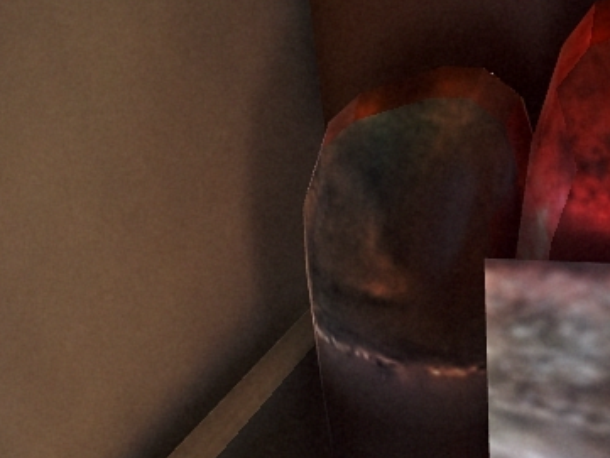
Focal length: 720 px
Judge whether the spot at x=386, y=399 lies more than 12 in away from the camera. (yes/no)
No.
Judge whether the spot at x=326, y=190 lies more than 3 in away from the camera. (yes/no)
Yes.
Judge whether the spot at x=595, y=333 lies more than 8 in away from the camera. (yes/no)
No.
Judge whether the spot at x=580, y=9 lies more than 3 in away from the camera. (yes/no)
Yes.
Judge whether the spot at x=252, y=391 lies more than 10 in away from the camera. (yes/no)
No.
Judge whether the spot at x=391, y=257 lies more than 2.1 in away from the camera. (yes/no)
Yes.
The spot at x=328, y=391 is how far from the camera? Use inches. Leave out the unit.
6.0
